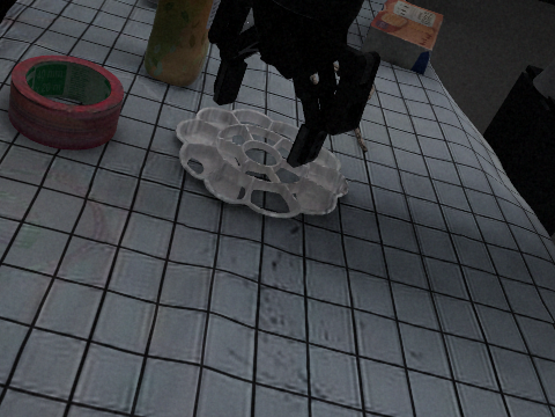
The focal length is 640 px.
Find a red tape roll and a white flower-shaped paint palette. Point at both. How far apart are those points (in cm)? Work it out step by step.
Red tape roll: pixel (64, 73), depth ≈ 62.7 cm
White flower-shaped paint palette: pixel (215, 130), depth ≈ 65.5 cm
Offset across the image ≈ 15.9 cm
Depth offset = 65.5 - 62.7 = 2.8 cm
Total distance = sqrt(offset across the image^2 + depth offset^2) = sqrt(15.9^2 + 2.8^2) = 16.1 cm
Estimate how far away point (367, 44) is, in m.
0.95
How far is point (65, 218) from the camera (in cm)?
50.8
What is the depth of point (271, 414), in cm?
41.2
